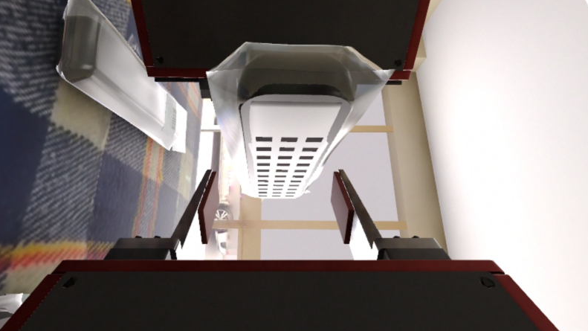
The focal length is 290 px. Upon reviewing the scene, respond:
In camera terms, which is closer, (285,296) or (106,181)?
(285,296)

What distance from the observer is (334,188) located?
0.189 meters

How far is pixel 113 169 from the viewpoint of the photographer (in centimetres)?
22.1

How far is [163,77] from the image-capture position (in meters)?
0.178

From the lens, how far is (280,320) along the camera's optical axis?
0.288ft

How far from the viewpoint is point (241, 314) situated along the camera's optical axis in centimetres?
8.9

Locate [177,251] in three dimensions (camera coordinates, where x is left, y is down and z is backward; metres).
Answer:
(0.048, 0.035, -0.117)

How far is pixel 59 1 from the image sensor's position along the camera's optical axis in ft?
0.523

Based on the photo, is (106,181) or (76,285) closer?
(76,285)

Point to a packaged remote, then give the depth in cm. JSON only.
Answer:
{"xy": [259, 127], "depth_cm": 11.2}

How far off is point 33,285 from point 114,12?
19.8 cm

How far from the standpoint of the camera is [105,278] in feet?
0.317

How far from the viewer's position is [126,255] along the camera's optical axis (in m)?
0.109

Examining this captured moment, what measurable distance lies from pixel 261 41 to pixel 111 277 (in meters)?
0.134

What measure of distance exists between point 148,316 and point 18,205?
4.28 inches

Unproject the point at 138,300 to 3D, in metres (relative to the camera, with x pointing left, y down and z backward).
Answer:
(0.049, 0.042, -0.090)

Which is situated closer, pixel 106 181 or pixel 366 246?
pixel 366 246

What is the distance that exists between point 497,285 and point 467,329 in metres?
0.024
